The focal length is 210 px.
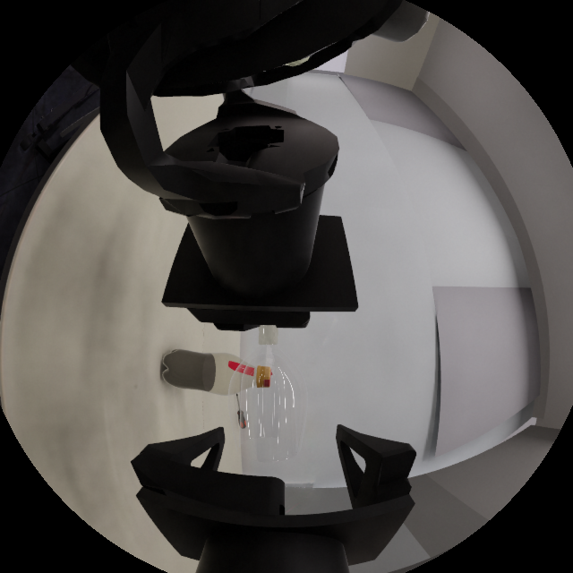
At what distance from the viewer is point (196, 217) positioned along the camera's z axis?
0.201 ft

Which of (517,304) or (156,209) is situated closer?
(156,209)

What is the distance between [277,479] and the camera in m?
0.062

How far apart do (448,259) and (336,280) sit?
120.9cm

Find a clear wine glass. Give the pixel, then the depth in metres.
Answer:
[279,393], 0.140 metres

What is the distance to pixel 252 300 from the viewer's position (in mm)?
102

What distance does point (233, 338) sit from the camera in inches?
27.10

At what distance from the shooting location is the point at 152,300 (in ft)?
0.792

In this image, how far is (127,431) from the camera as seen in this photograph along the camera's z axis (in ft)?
0.496

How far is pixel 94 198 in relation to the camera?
0.412ft

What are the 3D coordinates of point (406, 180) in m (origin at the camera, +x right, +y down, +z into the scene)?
(0.774, -0.682, 1.103)

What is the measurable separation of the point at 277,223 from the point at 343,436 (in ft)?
0.462

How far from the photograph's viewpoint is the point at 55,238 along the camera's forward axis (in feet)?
0.295

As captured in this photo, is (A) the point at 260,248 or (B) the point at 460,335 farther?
(B) the point at 460,335

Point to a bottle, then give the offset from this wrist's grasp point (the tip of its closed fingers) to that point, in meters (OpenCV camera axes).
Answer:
(218, 372), offset (-0.081, -0.006, 0.106)

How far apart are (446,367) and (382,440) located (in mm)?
1022

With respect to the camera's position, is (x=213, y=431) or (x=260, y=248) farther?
(x=213, y=431)

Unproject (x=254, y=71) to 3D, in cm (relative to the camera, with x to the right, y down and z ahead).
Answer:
(-0.5, -3.7, 2.3)

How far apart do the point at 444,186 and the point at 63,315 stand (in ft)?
5.951
